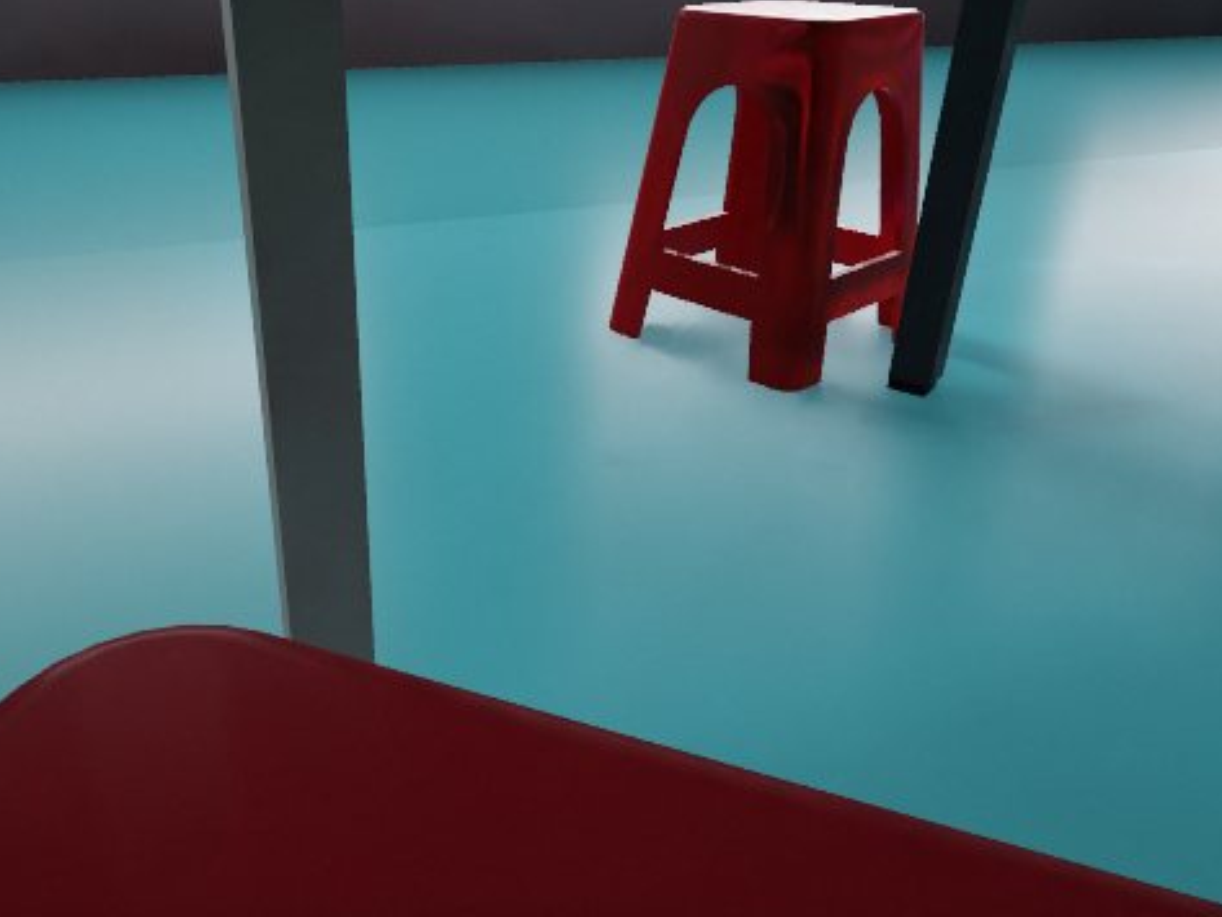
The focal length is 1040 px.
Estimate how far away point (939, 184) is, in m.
1.285
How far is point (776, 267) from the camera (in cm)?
137.3
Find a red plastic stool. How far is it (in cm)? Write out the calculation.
Position in the image: (804, 96)
Endpoints: (749, 347), (818, 2)
Size in pixels = sqrt((818 - 749)^2 + (347 - 2)^2) = 352 px
True size ≈ 44.3 cm
Distance from the camera = focal length * true size / size in pixels = 1040 * 44.3 / 352 = 130.9 cm
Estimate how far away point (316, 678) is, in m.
0.159
